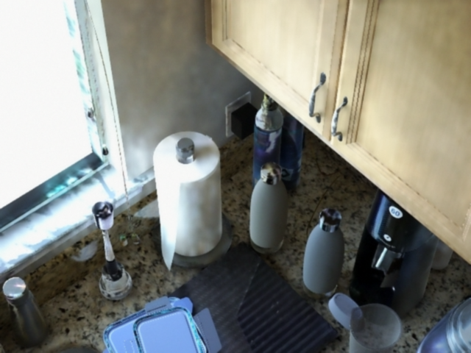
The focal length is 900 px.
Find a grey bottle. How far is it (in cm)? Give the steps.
Location: (324, 279)
Edges: (305, 251), (343, 256)
Span in pixels = √((343 - 305)² + (256 - 251)²) = 38 px
Real span ≈ 8.1 cm
Depth = focal length × real span / span in pixels = 900 × 8.1 / 38 = 191.8 cm
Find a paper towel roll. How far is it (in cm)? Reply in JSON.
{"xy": [179, 173], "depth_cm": 185.7}
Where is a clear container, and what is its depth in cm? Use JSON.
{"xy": [372, 329], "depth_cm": 187.6}
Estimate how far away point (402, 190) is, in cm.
152.8
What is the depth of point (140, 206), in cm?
204.1
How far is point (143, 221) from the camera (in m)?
2.076
